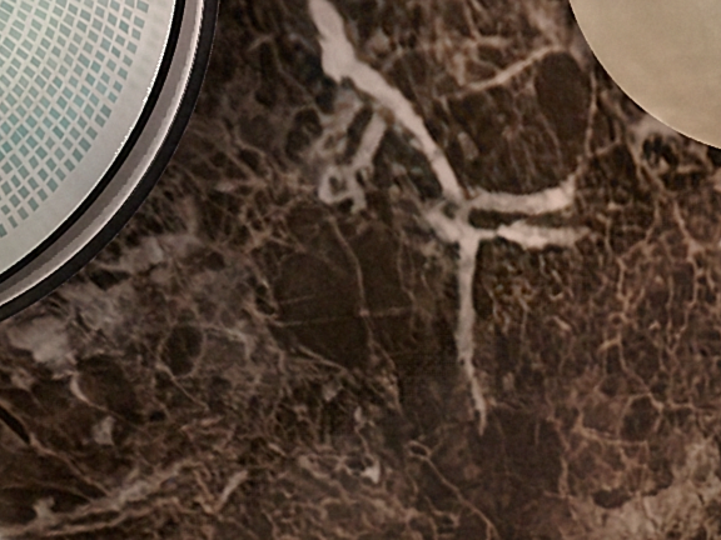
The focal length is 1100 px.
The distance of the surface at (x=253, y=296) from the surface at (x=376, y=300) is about 0.026 m.
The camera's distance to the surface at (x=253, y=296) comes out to 0.230 m.
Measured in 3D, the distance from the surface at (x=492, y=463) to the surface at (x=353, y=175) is 0.075 m.
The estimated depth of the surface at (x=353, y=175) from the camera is 0.226 m.
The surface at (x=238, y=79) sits 0.216 m from the camera.
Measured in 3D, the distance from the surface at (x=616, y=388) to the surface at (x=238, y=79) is 0.110 m.
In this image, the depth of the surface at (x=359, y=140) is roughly 0.224 m.
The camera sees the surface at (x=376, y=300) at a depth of 0.235 m.
